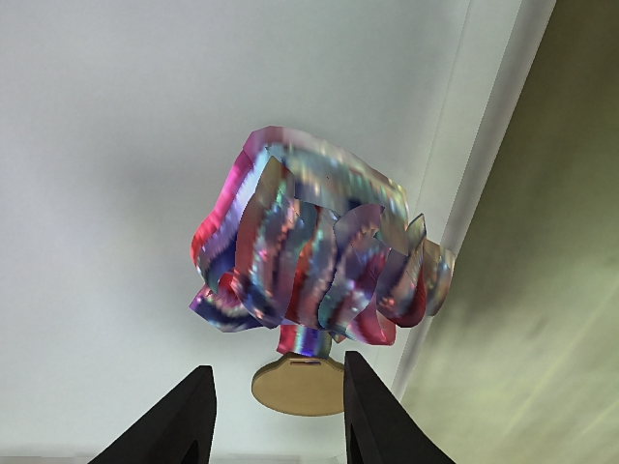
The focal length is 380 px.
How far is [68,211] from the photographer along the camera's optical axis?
0.282 ft

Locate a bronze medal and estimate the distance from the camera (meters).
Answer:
(315,261), 0.062 meters

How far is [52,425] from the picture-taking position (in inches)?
6.14

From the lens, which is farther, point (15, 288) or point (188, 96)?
point (15, 288)

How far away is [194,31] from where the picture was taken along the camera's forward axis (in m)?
0.063

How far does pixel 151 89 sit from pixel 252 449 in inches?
6.39

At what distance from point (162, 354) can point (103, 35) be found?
95 mm

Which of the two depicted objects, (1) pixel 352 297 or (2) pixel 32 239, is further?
(2) pixel 32 239

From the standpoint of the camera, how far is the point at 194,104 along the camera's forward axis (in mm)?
70

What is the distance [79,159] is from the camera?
7.8 cm

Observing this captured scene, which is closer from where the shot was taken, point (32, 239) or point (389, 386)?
point (32, 239)

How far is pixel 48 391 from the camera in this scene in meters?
0.138

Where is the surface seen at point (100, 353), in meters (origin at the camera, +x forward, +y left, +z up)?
(0.122, 0.068, -0.040)

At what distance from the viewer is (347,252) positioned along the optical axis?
0.062 metres

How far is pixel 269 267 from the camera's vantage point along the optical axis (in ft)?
0.211

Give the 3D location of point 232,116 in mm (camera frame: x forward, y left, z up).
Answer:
(72, 15, 22)

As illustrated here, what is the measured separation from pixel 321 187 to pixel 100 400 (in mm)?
133

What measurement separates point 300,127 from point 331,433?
0.453 feet
